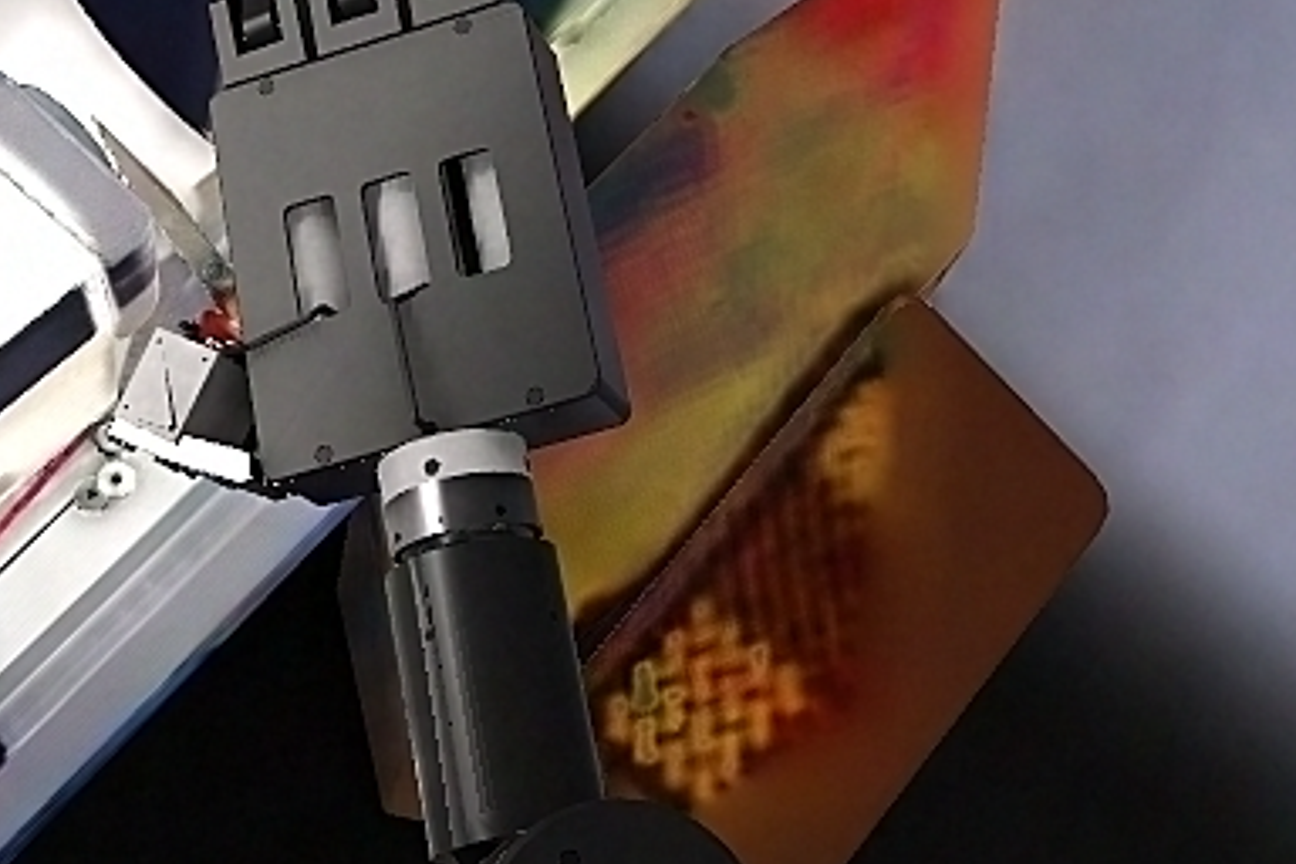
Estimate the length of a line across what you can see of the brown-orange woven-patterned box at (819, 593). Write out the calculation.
True size ≈ 22.2 cm
Opposite edges: (715, 509), (963, 708)
Size in pixels = √((963 - 715)² + (708 - 509)²) = 318 px
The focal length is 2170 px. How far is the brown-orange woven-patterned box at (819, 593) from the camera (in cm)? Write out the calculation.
Distance from the camera = focal length × true size / size in pixels = 2170 × 22.2 / 318 = 151.5 cm
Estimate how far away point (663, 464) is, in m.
1.627
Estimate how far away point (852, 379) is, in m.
1.615
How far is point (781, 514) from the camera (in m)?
1.565
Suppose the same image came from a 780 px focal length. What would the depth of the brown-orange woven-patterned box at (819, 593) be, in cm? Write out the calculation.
Distance from the camera = focal length × true size / size in pixels = 780 × 22.2 / 318 = 54.5 cm
